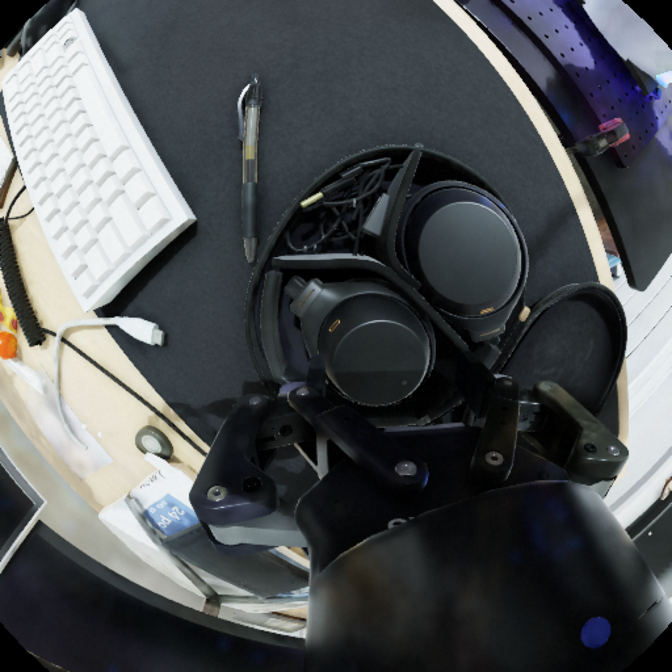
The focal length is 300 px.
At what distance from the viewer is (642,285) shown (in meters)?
0.237

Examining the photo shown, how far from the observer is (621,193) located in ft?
0.671

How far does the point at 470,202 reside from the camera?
14.0 centimetres

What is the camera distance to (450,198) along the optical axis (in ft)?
0.479

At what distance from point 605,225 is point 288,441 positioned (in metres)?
1.354

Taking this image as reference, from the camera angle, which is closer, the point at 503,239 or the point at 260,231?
the point at 503,239

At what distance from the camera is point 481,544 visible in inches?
1.26

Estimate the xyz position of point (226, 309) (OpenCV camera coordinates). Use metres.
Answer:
(-0.083, -0.020, 0.219)

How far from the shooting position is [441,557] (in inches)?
1.29

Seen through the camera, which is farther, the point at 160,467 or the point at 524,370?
the point at 160,467

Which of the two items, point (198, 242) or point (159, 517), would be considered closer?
point (198, 242)

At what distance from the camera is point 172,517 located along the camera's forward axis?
0.918 ft

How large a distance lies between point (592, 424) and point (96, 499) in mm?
570

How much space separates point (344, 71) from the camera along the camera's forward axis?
159 millimetres

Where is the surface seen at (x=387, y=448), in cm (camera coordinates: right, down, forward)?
(1.5, 3.1, 8.0)

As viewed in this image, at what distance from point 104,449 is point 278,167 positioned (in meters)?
0.364

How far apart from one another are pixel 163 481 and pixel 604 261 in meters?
0.492
